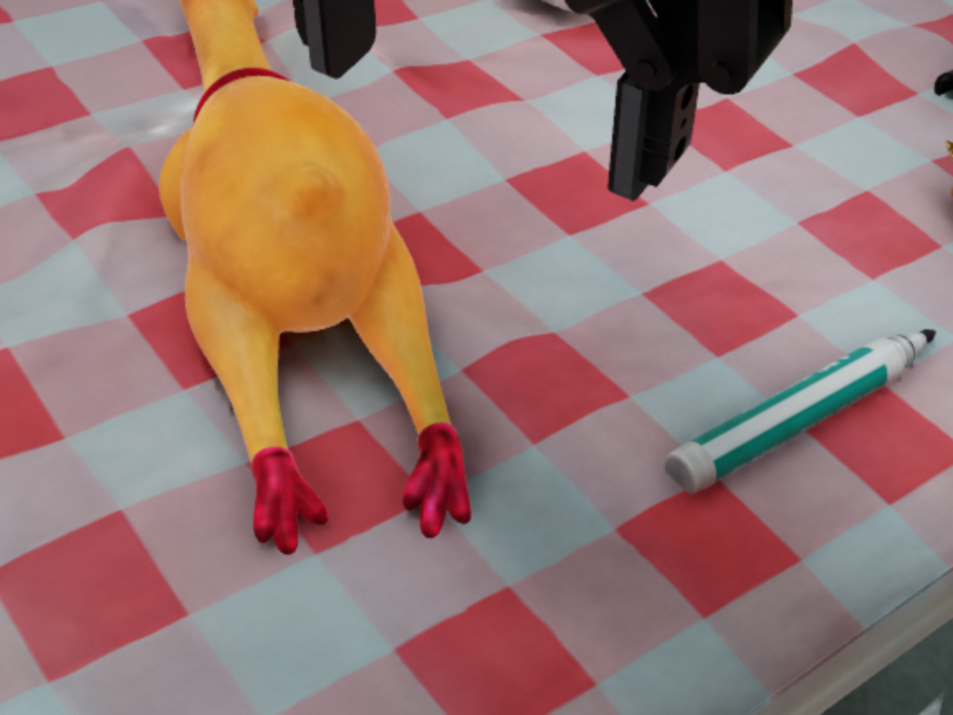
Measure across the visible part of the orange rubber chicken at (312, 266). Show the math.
Real size ~ 7.5 cm
Edge pixels: (185, 299), (405, 243)
Size in pixels = sqrt((405 - 185)**2 + (299 - 243)**2) = 227 px
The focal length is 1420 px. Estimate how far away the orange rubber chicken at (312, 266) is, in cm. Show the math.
Distance = focal length * real size / size in pixels = 1420 * 7.5 / 227 = 46.9 cm
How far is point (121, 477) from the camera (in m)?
0.424
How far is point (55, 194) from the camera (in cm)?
52.7
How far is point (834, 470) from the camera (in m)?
0.459
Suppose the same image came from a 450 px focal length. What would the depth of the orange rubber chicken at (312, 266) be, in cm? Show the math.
Distance = focal length * real size / size in pixels = 450 * 7.5 / 227 = 14.9 cm
